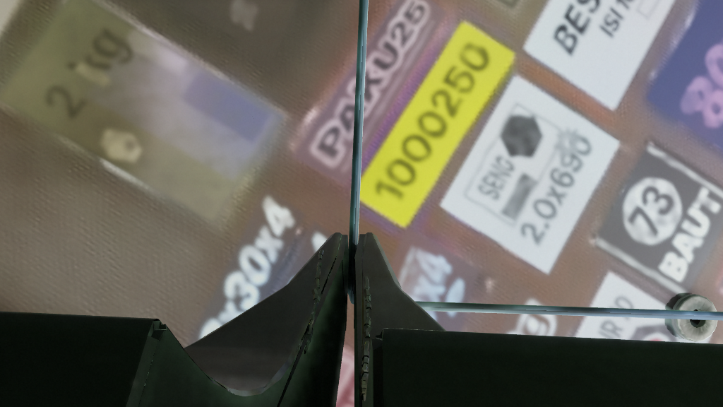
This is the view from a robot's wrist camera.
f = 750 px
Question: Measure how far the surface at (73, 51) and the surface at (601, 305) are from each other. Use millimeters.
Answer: 234

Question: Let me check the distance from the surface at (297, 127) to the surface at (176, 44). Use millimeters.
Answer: 56

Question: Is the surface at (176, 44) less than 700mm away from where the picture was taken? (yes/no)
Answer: Yes.

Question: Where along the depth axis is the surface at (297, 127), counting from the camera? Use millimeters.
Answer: 296

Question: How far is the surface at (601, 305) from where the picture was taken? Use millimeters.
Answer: 316

